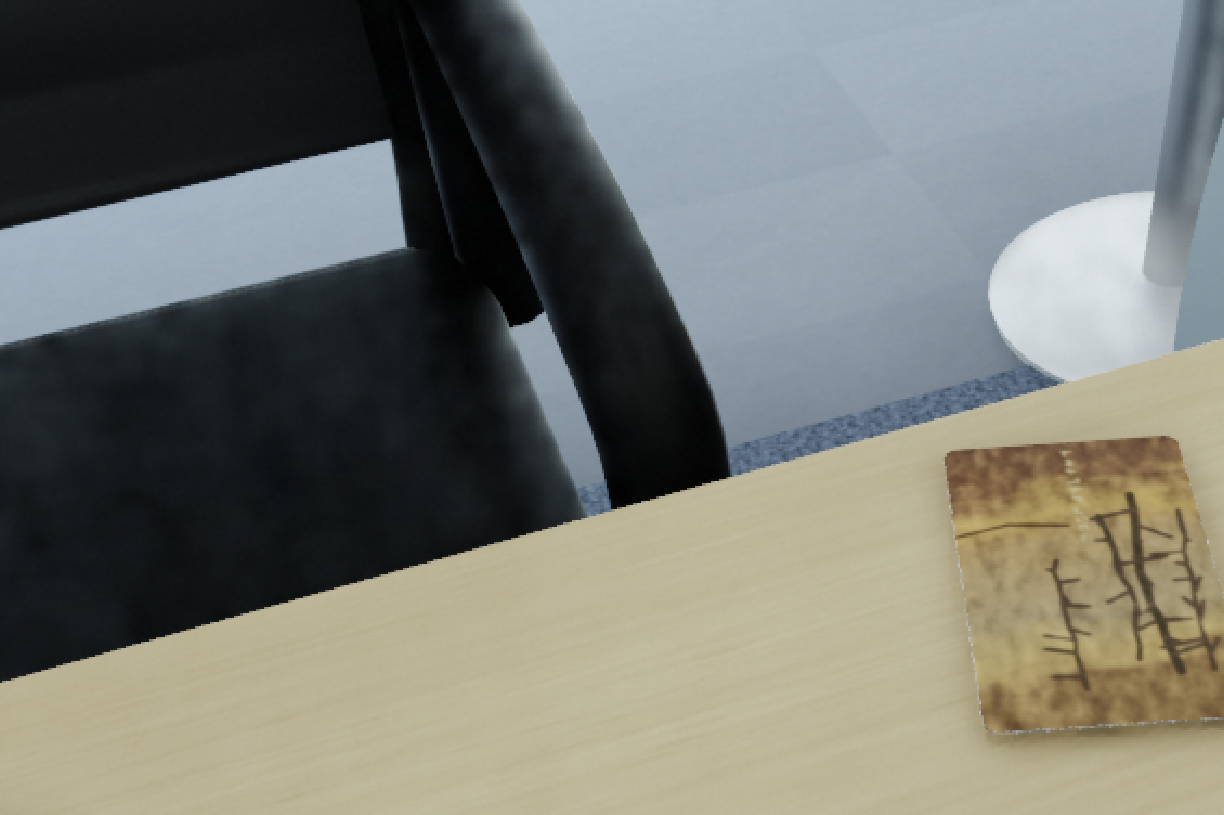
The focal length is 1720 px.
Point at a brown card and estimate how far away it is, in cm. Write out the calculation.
Location: (1105, 538)
Edges: (964, 603), (1214, 566)
Apparent size = sqrt((1214 - 964)**2 + (603 - 566)**2) = 253 px
Actual size ~ 5.4 cm
Distance = focal length * actual size / apparent size = 1720 * 5.4 / 253 = 36.7 cm
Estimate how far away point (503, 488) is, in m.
0.76
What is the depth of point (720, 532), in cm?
38.5
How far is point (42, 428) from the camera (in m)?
0.81
